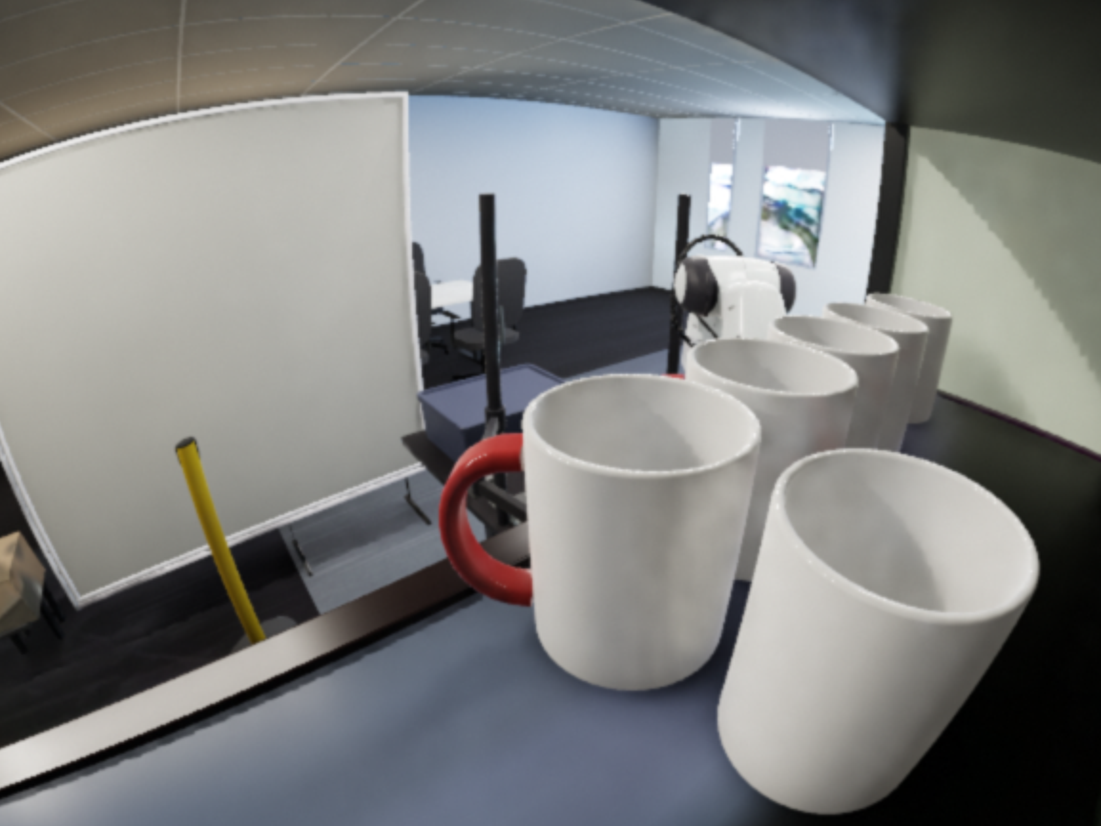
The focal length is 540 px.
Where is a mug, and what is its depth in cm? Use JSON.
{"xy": [615, 525], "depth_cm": 15.6}
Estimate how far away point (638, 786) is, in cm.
15.4
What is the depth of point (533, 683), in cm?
19.4
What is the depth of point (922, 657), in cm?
10.0
